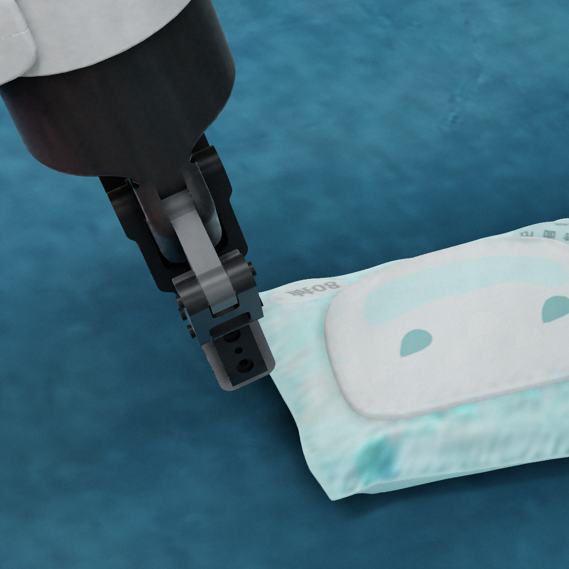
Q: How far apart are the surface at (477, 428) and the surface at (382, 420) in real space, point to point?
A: 3.7 cm
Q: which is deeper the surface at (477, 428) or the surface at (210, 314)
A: The surface at (477, 428)
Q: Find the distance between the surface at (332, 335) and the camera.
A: 86.2 cm
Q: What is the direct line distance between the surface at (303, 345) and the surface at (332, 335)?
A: 1.3 cm
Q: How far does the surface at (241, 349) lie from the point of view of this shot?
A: 80.0 cm
